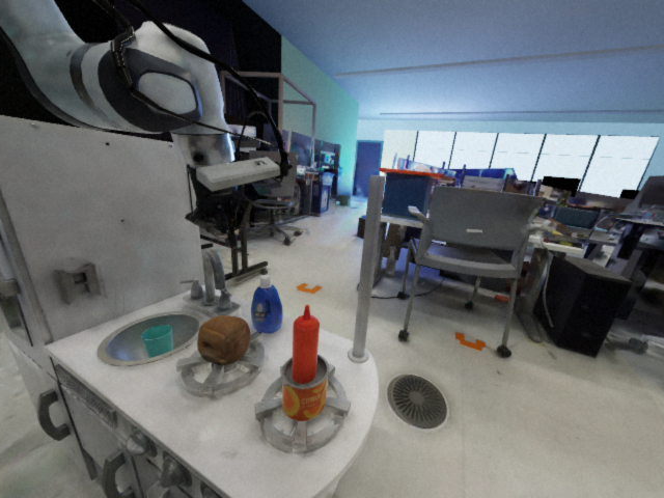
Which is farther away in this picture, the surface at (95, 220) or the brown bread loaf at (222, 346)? The surface at (95, 220)
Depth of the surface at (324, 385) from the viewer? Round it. 32 cm
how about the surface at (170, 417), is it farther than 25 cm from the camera Yes
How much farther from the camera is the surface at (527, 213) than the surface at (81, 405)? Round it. 44 cm
